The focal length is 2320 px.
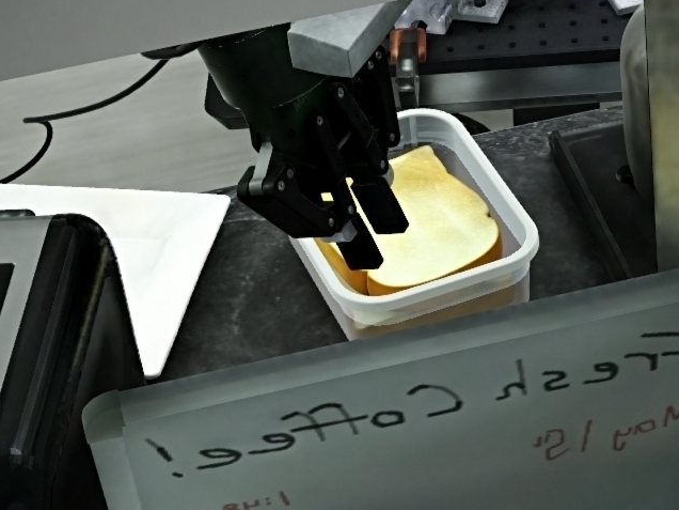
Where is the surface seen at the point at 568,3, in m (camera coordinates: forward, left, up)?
(1.934, -0.191, 0.209)

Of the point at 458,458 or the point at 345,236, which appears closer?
the point at 458,458

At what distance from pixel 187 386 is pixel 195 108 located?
234.1 centimetres

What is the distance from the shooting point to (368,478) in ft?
3.246

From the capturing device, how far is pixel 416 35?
188.5 cm

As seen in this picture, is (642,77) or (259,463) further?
(642,77)

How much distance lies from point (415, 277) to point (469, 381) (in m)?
0.484

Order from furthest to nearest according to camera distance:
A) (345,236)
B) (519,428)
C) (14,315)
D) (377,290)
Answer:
(377,290)
(345,236)
(14,315)
(519,428)

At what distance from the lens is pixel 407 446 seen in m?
0.976

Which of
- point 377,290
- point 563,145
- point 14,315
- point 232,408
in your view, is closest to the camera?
point 232,408

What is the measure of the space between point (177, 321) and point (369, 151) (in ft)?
0.704

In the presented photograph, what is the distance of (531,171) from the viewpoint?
61.92 inches

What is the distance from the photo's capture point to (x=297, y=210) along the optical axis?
1261mm

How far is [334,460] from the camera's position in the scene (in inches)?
38.26

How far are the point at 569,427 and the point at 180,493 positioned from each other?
0.168 metres

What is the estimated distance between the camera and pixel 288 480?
97.6cm

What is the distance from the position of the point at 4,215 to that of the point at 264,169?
17.3 centimetres

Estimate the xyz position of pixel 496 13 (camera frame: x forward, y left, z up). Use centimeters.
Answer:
(191.8, -13.0, 19.9)

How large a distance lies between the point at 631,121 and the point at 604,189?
6.2 centimetres

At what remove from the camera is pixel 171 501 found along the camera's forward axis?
969 millimetres

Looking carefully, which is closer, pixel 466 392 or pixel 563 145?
pixel 466 392

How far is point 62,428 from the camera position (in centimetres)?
117.1

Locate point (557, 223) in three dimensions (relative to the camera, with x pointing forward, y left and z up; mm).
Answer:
(1524, -143, 20)
